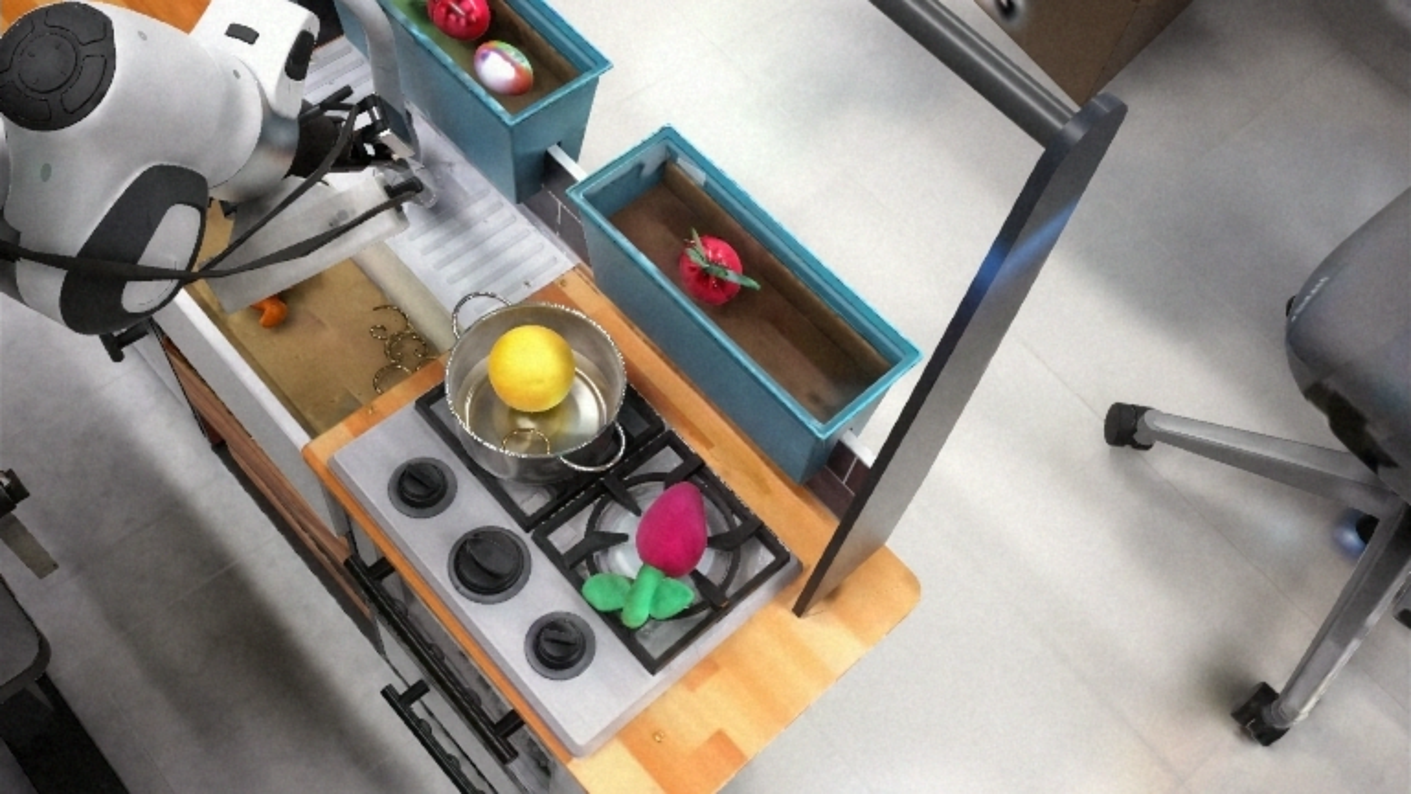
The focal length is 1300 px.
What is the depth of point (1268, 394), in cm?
182.6
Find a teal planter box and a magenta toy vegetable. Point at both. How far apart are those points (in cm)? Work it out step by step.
Teal planter box: at (836, 351), depth ≈ 92.9 cm
Magenta toy vegetable: at (673, 528), depth ≈ 90.7 cm
Difference in the image plane ≈ 17.0 cm
Depth difference = 92.9 − 90.7 = 2.2 cm
Distance = √(difference in the image plane² + depth difference²) = √(17.0² + 2.2²) = 17.1 cm
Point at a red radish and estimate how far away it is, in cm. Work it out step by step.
Pixel: (722, 271)
Edges: (685, 285), (734, 251)
Apparent size = √((734 − 685)² + (285 − 251)²) = 60 px
Actual size ≈ 4.3 cm
Distance from the camera = focal length × actual size / apparent size = 1300 × 4.3 / 60 = 93.2 cm
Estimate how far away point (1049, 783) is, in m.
1.515
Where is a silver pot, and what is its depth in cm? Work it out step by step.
Pixel: (579, 447)
Edges: (535, 301), (535, 484)
Apparent size = 484 − 301 = 183 px
Actual size ≈ 13.6 cm
Distance from the camera = focal length × actual size / apparent size = 1300 × 13.6 / 183 = 96.6 cm
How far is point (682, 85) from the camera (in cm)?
197.5
